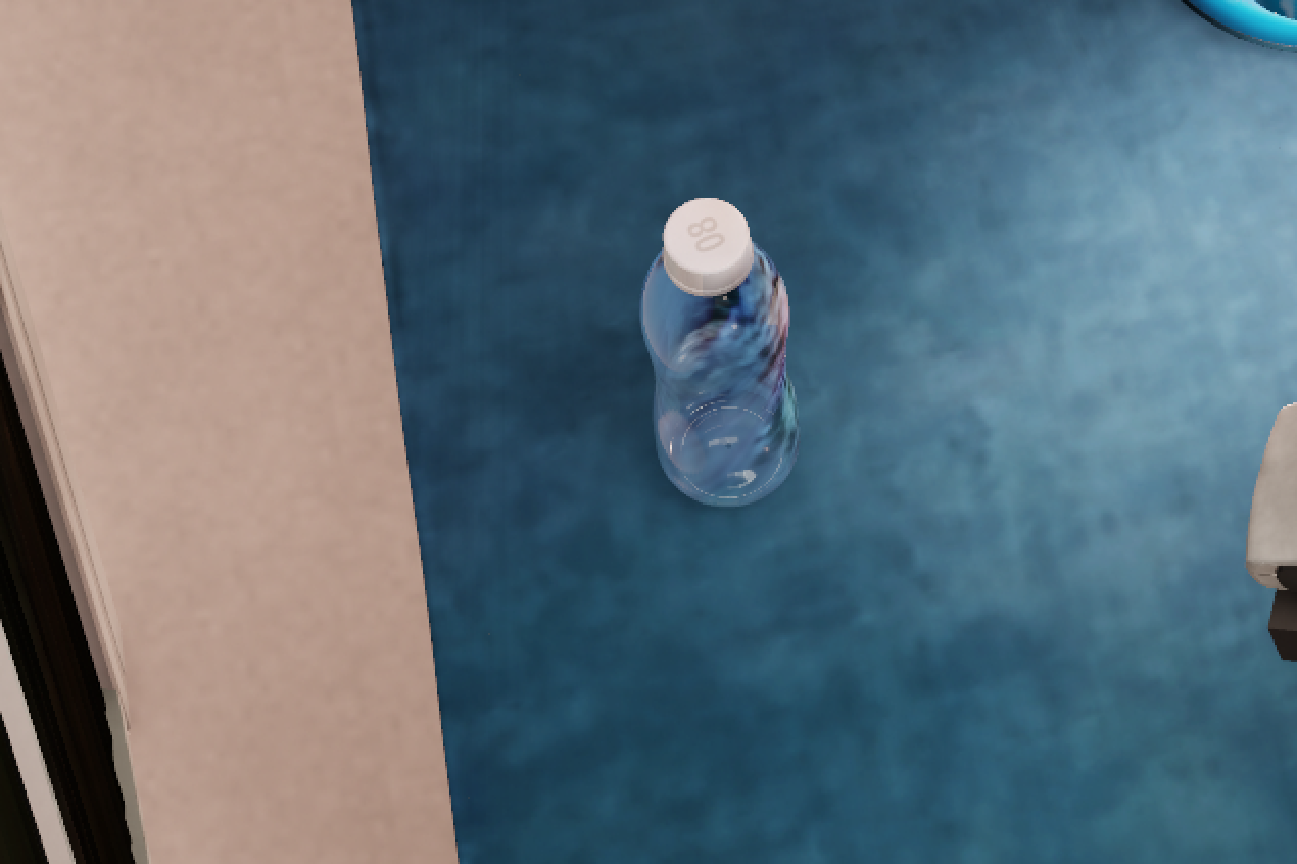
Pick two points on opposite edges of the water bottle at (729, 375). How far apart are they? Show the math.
Actual size ≈ 4.8 cm
Opposite edges: (655, 382), (785, 370)
Size in pixels = √((785 − 655)² + (382 − 370)²) = 131 px
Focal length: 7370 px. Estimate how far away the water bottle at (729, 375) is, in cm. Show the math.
Depth = focal length × actual size / size in pixels = 7370 × 4.8 / 131 = 270.0 cm
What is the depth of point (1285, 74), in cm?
282.9
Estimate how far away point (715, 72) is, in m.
2.852
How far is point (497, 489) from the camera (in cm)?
277.4
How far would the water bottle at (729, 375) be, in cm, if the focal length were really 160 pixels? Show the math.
Depth = focal length × actual size / size in pixels = 160 × 4.8 / 131 = 5.9 cm
